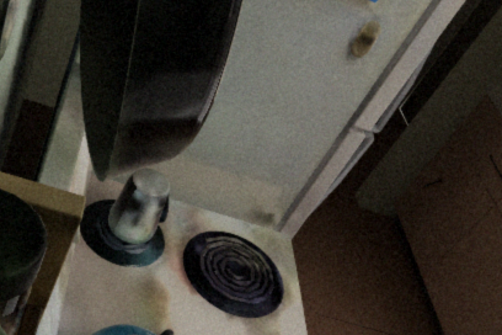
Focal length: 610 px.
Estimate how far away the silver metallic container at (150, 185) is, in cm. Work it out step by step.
Physical size ≈ 15.8 cm
Edge pixels: (123, 240), (161, 173)
Size in the image = √((161 − 123)² + (240 − 173)²) = 77 px
Depth = focal length × physical size ÷ size in the image = 610 × 15.8 ÷ 77 = 125.2 cm
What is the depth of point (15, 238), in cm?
19.4
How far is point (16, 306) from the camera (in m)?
0.202
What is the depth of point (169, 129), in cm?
29.6
